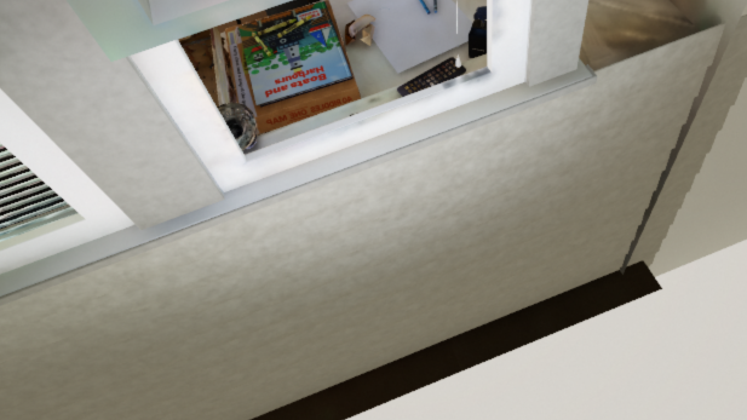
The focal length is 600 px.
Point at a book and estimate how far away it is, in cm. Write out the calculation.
Position in the image: (311, 49)
Edges: (248, 67), (338, 40)
Apparent size = √((338 − 248)² + (67 − 40)²) = 94 px
Real size ≈ 20.2 cm
Distance = focal length × real size / apparent size = 600 × 20.2 / 94 = 128.9 cm
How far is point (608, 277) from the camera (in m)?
2.117
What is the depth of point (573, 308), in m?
2.071
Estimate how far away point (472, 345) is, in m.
2.038
